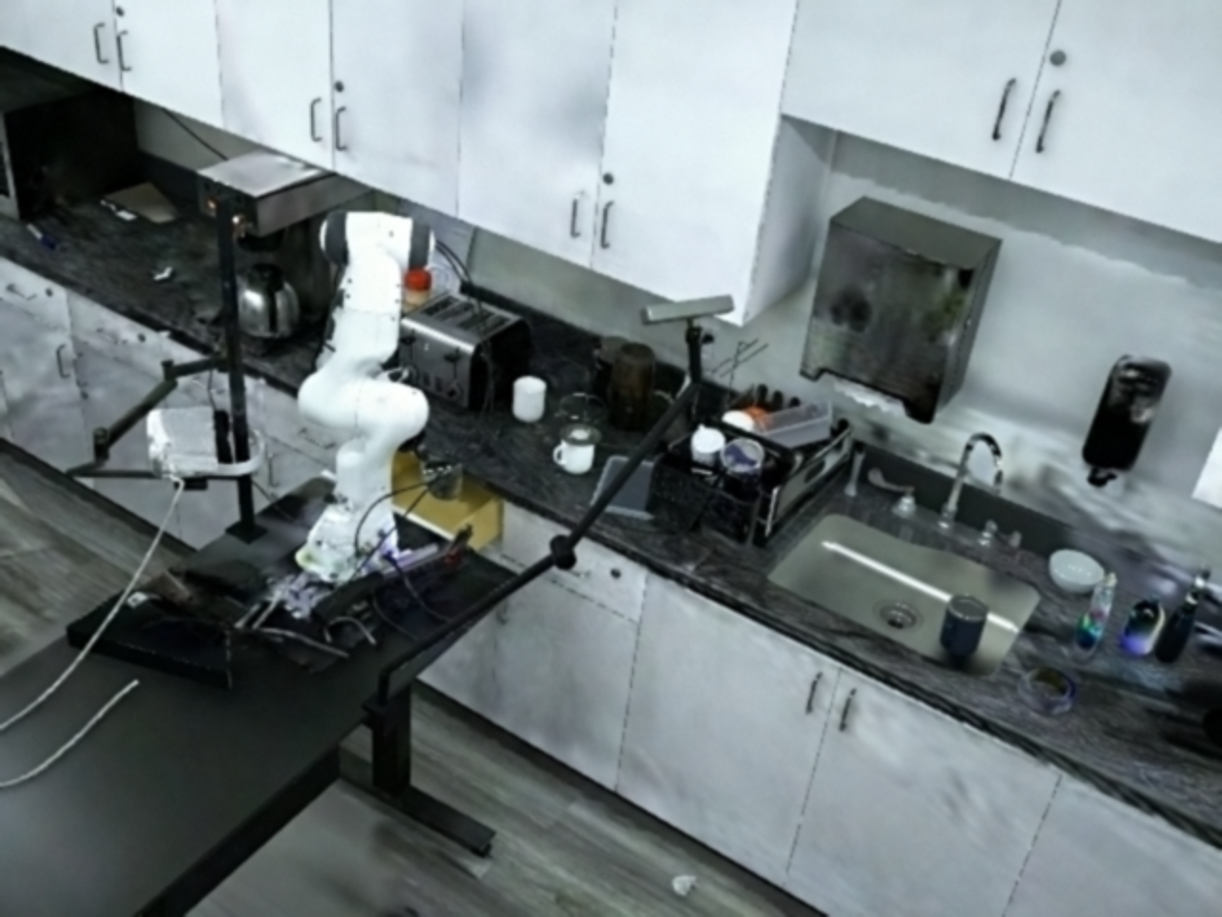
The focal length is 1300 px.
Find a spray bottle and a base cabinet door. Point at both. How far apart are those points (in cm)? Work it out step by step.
Spray bottle: at (1180, 633), depth ≈ 265.9 cm
Base cabinet door: at (925, 833), depth ≈ 275.7 cm
Difference in the image plane ≈ 66.7 cm
Depth difference = 275.7 - 265.9 = 9.8 cm
Total distance = sqrt(difference in the image plane^2 + depth difference^2) = sqrt(66.7^2 + 9.8^2) = 67.4 cm
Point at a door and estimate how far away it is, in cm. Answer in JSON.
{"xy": [398, 109], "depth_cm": 310.9}
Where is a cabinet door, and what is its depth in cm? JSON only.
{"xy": [539, 151], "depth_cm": 292.4}
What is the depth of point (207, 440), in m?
2.619
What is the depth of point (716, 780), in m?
3.051
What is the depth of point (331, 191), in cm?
337.7
